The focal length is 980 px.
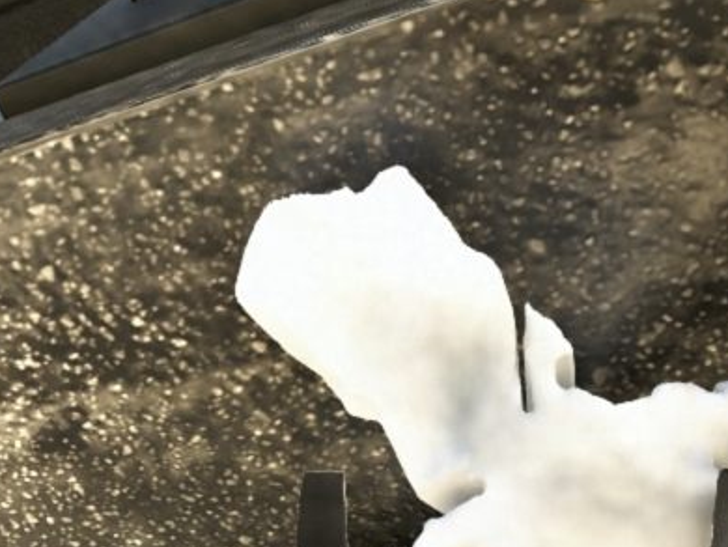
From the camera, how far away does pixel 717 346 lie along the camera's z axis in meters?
0.243

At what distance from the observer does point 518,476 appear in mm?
179

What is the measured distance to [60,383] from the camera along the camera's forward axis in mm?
265

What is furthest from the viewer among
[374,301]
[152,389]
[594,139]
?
[152,389]

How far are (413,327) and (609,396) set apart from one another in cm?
8.3

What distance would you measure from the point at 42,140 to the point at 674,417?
0.155 metres

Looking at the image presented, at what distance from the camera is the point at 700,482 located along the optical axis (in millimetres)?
169

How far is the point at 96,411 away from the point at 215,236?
6.8 centimetres

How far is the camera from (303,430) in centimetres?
26.5

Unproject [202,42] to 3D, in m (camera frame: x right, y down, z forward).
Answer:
(-0.066, -0.094, 0.401)

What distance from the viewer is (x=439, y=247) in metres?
0.183

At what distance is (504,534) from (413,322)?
0.144 ft

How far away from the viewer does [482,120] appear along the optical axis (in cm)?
22.1

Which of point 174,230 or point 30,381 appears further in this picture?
point 30,381

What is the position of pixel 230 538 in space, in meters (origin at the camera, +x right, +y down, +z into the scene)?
(-0.040, 0.079, 0.286)

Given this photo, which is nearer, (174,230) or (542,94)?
(542,94)

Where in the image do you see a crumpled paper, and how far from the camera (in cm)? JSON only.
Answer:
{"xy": [378, 280], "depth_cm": 19.5}

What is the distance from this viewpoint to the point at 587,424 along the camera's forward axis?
172 millimetres
